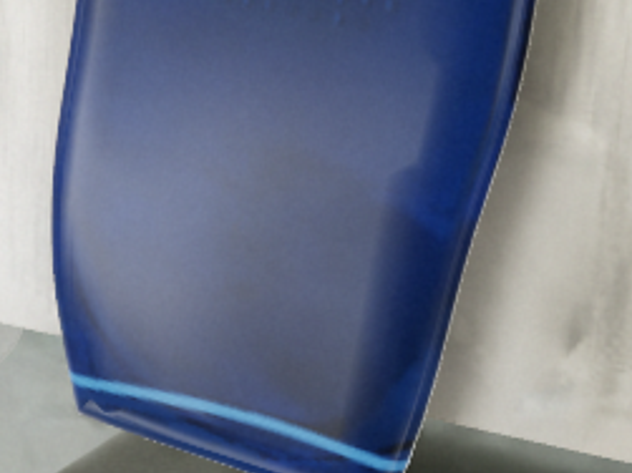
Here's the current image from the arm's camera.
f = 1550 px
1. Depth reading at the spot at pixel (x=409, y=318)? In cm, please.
27.7 centimeters
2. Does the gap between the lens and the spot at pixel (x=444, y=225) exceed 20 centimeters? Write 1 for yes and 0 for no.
1
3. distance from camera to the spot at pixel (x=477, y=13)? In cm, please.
25.7 centimeters
